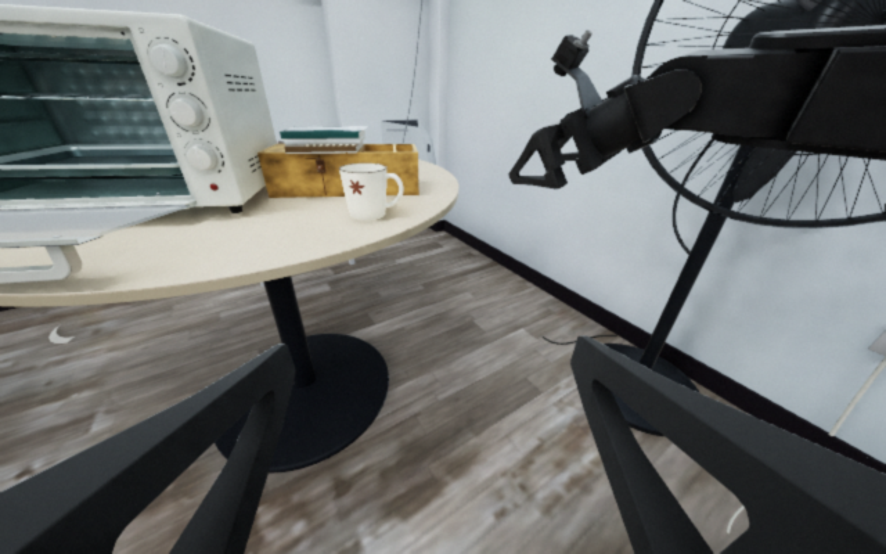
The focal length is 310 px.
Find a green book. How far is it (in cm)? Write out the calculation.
Pixel: (288, 133)
Opposite edges: (279, 134), (365, 134)
Size in pixels = 365 − 279 = 86 px
Physical size ≈ 16.5 cm
Depth = focal length × physical size / size in pixels = 310 × 16.5 / 86 = 59.5 cm
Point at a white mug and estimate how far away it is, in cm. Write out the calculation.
Pixel: (368, 182)
Opposite edges: (345, 191), (402, 191)
Size in pixels = 402 − 345 = 57 px
Physical size ≈ 9.6 cm
Depth = focal length × physical size / size in pixels = 310 × 9.6 / 57 = 52.2 cm
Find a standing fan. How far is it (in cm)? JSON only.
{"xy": [769, 164], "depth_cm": 69.3}
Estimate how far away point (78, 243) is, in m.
0.320
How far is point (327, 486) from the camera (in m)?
0.860
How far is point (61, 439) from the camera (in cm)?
95.8
